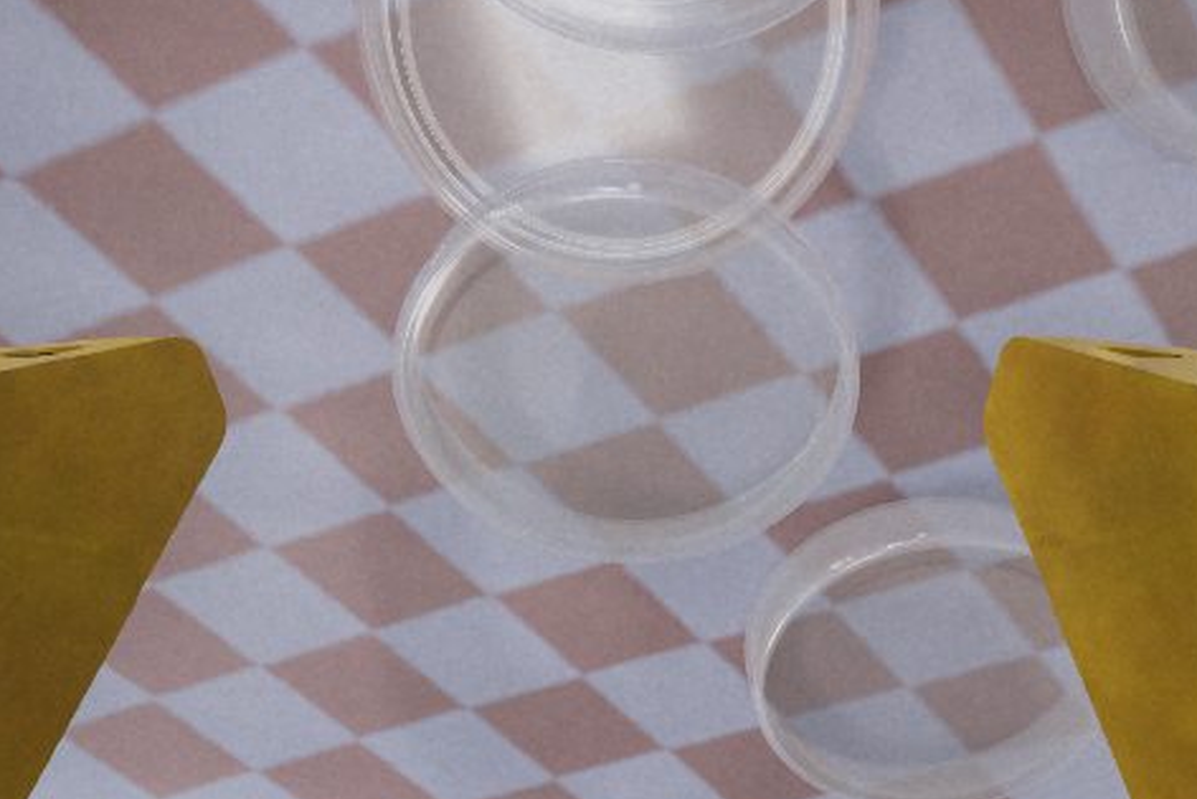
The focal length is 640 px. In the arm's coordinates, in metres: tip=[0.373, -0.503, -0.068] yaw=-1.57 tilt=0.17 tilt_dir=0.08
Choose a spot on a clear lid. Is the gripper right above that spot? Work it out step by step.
Clear lid: pixel (554, 409)
Spot straight below the gripper: (618, 300)
Error right in the picture ≈ -0.012 m
Error up in the picture ≈ -0.022 m
Picture right, in the arm's axes = (cos(yaw), sin(yaw)) = (cos(-1.57), sin(-1.57)) = (0.001, -1.000)
Picture up, in the arm's axes = (-sin(yaw), cos(yaw)) = (1.000, 0.001)
Move = error right × picture right + error up × picture up = -0.012 × (0.001, -1.000) + (-0.022) × (1.000, 0.001) = (-0.022, 0.012) m
New position = tip + move = (0.373, -0.503) + (-0.022, 0.012) = (0.351, -0.491) m
Distance to move = √((-0.022)² + 0.012²) = 0.025 m
Lined up (within 0.02 m)? 0.025 ≥ 0.02, so no
